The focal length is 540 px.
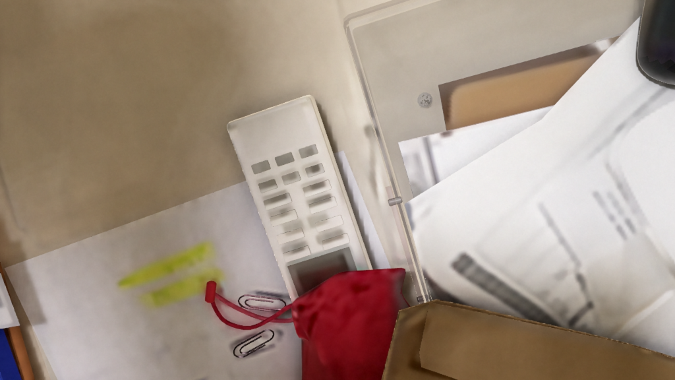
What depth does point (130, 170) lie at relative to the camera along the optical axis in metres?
0.297

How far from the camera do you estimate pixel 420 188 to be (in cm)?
25.0

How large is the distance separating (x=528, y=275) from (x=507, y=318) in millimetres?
23

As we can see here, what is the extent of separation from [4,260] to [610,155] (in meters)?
0.322

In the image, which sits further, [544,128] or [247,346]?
[247,346]

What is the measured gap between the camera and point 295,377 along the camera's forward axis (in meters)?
0.316

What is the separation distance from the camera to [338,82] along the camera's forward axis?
0.284 meters

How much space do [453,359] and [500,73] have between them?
12.8cm

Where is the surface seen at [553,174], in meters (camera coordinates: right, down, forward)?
(0.095, -0.007, 0.240)

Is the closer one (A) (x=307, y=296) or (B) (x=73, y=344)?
(A) (x=307, y=296)

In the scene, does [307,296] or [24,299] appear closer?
[307,296]

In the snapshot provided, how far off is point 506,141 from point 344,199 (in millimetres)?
83

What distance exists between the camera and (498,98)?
0.245 meters

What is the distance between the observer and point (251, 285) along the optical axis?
1.004 ft

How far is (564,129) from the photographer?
0.783ft

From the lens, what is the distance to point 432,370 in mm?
237

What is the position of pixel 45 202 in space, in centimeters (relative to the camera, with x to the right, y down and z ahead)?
(-16.2, 0.7, 30.1)
